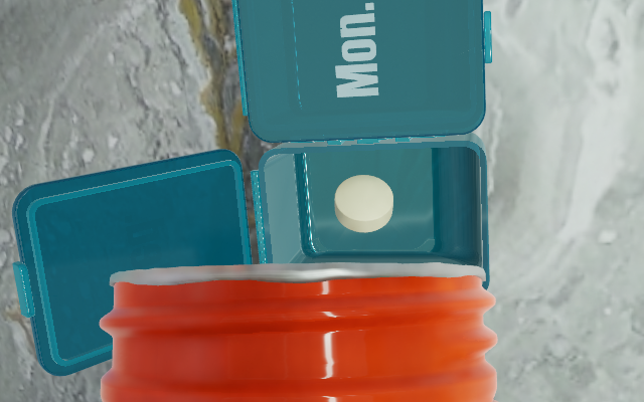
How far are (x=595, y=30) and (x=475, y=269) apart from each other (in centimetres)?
7.3

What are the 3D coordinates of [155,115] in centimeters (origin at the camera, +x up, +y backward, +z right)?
(1.8, -14.8, -3.5)

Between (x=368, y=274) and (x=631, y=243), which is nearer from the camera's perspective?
(x=368, y=274)

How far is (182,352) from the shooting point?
62 millimetres

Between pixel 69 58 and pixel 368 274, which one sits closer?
pixel 368 274

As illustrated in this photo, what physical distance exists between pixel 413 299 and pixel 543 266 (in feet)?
0.269

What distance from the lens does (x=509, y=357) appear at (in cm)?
14.2

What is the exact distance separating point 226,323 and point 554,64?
0.299ft

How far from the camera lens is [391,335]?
0.062 m

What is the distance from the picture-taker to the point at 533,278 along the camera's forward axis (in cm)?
13.7

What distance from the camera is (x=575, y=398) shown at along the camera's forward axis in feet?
0.462

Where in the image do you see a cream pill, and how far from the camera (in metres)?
(352, 203), 0.129 metres

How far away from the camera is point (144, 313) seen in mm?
64

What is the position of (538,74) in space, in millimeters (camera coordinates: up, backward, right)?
(23, -128, 39)

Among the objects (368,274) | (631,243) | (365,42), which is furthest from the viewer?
(631,243)

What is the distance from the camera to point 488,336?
7.0 centimetres

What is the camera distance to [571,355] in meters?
0.139

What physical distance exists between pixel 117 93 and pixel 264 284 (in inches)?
3.96
